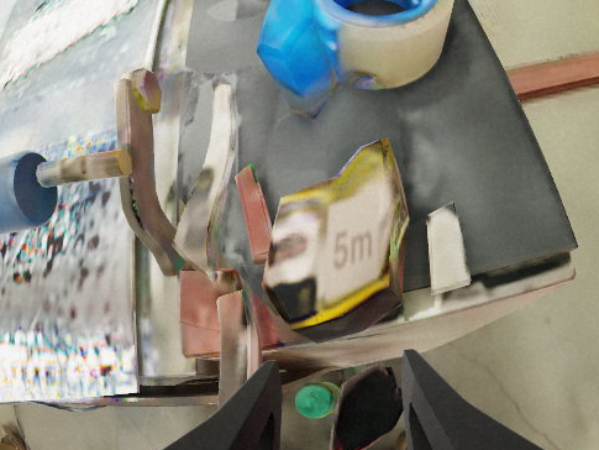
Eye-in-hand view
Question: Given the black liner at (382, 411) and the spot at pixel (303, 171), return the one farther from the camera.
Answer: the black liner at (382, 411)

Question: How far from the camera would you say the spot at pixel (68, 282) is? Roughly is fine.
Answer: about 23 cm

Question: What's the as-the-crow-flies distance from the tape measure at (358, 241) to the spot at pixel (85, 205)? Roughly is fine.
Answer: about 18 cm

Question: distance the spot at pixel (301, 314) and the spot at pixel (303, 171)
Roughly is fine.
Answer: about 9 cm

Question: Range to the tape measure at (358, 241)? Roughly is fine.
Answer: about 18 cm

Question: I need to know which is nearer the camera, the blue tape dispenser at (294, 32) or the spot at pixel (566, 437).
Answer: the blue tape dispenser at (294, 32)

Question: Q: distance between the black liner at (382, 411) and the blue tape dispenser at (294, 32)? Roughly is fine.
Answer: about 60 cm

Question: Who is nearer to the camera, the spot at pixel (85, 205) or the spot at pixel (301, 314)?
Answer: the spot at pixel (301, 314)

